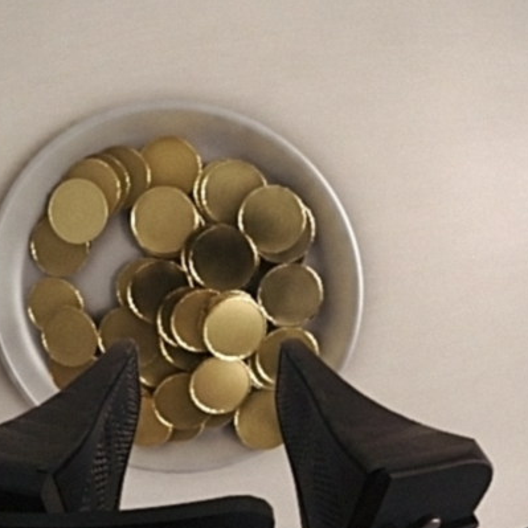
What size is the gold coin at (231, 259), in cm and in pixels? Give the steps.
Physical size ≈ 3.4 cm
Edge pixels: (189, 259), (256, 259)
Apparent size = 256 - 189 = 67 px
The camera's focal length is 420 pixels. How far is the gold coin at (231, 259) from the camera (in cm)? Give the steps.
Depth = focal length * physical size / apparent size = 420 * 3.4 / 67 = 21.3 cm
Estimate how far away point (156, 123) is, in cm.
20.7
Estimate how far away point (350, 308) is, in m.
0.206
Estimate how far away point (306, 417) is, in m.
0.089
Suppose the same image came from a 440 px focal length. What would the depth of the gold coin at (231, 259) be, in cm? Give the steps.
Depth = focal length * physical size / apparent size = 440 * 3.4 / 67 = 22.3 cm
